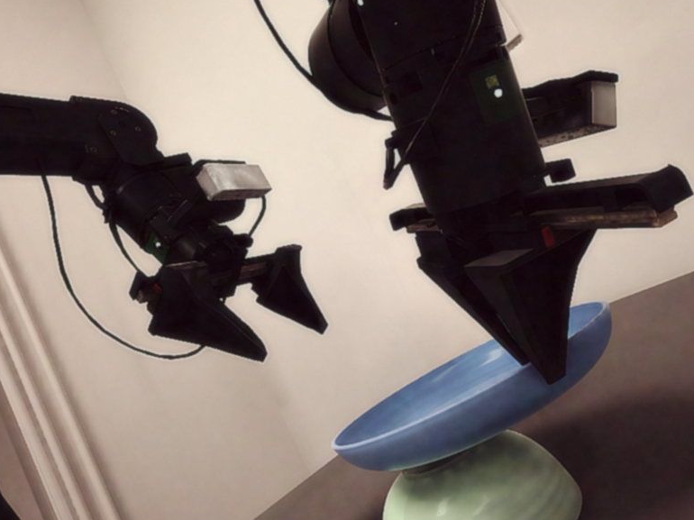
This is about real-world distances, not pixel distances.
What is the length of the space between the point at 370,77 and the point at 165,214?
9.23 inches

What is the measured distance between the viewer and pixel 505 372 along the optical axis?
39.6 cm

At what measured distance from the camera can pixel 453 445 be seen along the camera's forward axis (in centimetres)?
25.6

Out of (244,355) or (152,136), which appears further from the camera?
(152,136)

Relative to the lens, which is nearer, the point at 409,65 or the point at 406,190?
the point at 409,65

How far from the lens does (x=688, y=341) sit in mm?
483

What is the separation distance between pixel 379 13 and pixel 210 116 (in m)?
1.29

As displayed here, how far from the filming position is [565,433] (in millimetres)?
424

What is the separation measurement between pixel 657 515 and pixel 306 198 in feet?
3.41

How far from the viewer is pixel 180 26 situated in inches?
54.73

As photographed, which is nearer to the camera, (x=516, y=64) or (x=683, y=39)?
(x=683, y=39)

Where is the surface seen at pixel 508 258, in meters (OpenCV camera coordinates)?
(0.064, -0.001, 0.204)

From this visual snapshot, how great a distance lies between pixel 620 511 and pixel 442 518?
9.8 centimetres

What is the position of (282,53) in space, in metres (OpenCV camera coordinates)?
(-0.148, -0.472, 1.171)

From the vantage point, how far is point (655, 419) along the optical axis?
1.202 ft

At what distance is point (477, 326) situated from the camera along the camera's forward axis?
3.315 ft

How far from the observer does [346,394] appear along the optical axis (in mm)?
1314
